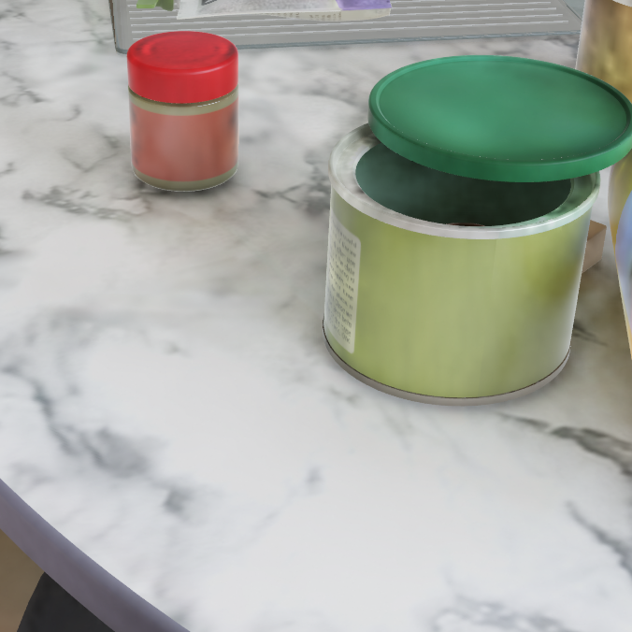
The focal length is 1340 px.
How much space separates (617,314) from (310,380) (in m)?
0.115

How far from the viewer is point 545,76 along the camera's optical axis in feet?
1.536

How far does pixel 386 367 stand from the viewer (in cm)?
41.9

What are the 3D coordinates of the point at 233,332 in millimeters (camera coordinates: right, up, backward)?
(-28, -6, -452)

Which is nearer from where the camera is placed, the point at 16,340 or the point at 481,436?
the point at 481,436

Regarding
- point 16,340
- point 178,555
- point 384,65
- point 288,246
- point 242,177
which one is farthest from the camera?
point 384,65

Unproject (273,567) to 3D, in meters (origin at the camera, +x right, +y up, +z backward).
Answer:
(-0.011, -0.067, -0.358)

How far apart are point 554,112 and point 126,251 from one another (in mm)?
164

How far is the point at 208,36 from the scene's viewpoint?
0.534 metres

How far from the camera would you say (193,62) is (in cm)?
51.1

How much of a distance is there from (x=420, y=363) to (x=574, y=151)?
82 millimetres

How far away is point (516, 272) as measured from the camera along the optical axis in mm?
396

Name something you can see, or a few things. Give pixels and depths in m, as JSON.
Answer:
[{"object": "jar", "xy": [157, 136], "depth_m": 0.521}, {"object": "green lid", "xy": [558, 134], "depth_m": 0.428}]

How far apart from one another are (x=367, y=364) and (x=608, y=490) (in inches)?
3.31

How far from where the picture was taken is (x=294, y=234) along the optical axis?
0.510 m

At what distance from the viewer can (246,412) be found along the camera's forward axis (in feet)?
1.360

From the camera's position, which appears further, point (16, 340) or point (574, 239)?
point (16, 340)

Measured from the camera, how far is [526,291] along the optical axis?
402mm
